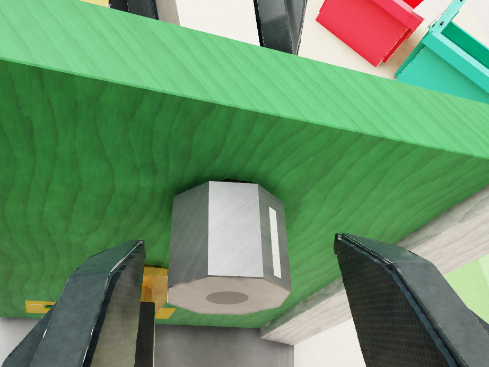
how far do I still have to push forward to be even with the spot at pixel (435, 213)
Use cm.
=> 1.5 cm.
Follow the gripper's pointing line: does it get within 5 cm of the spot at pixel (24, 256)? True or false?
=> False.
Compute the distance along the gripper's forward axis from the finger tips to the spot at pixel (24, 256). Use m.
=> 0.025 m ahead.
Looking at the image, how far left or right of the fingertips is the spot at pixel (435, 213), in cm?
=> It's 5.8 cm to the right.
